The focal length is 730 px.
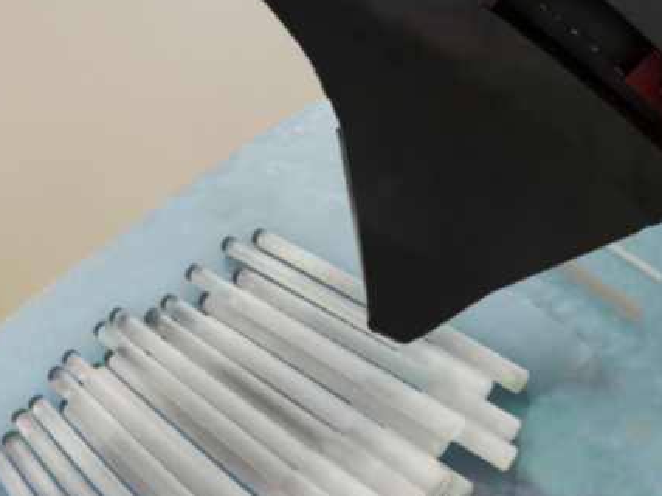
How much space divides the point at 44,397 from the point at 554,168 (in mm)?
252

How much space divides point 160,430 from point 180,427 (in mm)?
12

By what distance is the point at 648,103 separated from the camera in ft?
0.38

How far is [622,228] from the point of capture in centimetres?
12.5

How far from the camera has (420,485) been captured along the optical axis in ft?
0.81

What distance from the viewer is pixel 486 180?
0.12 metres

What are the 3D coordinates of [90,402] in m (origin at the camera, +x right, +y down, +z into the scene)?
(-0.098, 0.061, 0.280)

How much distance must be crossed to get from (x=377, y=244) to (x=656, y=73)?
65mm

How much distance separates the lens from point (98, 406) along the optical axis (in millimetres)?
279

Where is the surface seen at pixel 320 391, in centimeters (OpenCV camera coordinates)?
(-0.4, 5.6, 27.8)

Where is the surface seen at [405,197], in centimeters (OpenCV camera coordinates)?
(1.4, -0.9, 13.4)

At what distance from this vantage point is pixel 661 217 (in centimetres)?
12.0

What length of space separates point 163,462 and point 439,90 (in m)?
0.21

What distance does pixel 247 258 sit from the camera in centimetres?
33.8

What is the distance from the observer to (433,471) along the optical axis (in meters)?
0.25

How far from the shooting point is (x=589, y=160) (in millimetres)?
113
